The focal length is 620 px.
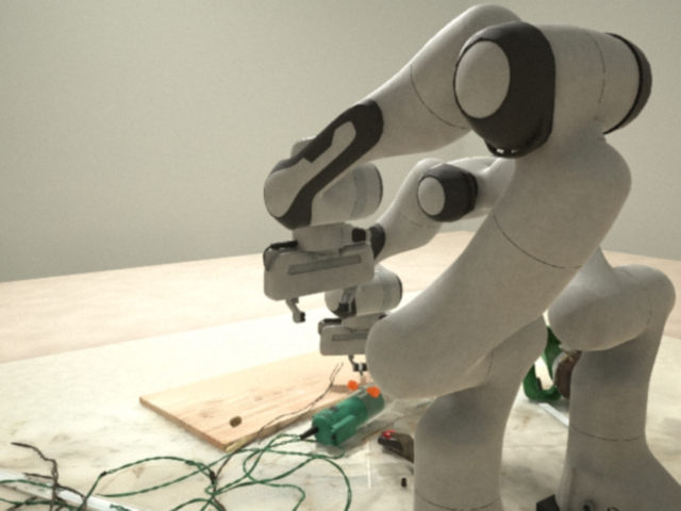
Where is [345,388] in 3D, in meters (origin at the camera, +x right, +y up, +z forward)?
(0.012, -0.322, 1.512)

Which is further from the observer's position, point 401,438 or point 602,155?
point 401,438

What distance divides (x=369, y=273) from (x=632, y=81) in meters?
0.57

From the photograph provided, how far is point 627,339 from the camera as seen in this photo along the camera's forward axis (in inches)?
35.10

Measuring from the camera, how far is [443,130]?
0.72 meters

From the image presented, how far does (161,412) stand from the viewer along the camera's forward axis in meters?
1.41

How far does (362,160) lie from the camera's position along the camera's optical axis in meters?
0.77

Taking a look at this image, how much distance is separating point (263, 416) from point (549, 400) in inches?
26.15

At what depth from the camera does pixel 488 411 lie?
75.6 cm

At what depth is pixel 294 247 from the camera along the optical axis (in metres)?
1.00

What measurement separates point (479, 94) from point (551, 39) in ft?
0.25

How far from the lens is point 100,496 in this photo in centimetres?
106.6

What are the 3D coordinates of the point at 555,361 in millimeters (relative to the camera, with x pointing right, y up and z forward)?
(491, -241, 1417)

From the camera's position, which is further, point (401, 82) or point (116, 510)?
point (116, 510)

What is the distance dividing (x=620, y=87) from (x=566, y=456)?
0.64 meters

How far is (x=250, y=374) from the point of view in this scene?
5.304 feet

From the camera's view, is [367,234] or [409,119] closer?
[409,119]
